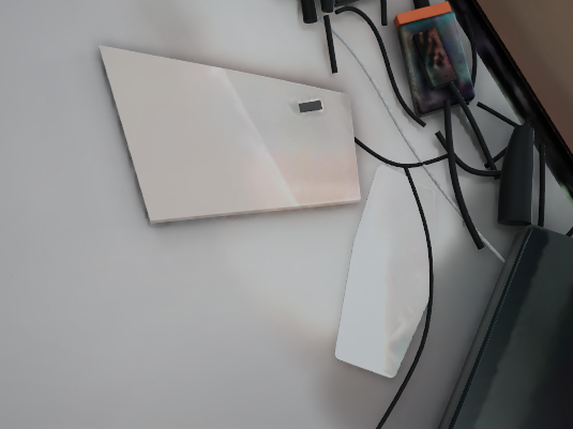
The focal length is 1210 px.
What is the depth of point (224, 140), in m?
0.98
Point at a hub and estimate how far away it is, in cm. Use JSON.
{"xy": [421, 57], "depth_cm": 98.7}
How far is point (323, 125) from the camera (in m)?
0.99
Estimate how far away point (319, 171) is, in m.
0.98
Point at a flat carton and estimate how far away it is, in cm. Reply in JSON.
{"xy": [199, 137], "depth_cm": 97.4}
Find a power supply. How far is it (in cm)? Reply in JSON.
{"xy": [557, 326], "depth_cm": 93.7}
